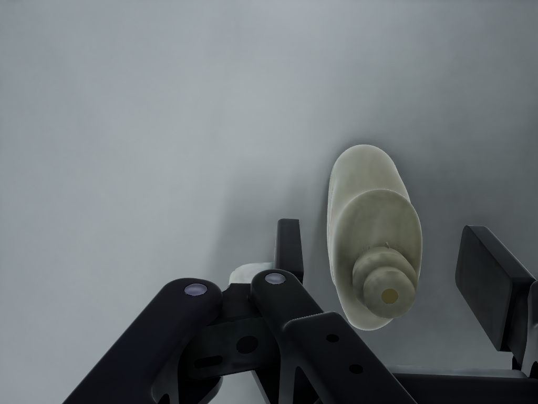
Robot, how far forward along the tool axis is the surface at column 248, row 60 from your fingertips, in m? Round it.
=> 0.07 m
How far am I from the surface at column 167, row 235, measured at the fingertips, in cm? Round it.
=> 11 cm
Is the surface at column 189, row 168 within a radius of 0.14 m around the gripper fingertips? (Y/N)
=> Y
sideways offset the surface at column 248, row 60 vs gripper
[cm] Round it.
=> 5 cm left
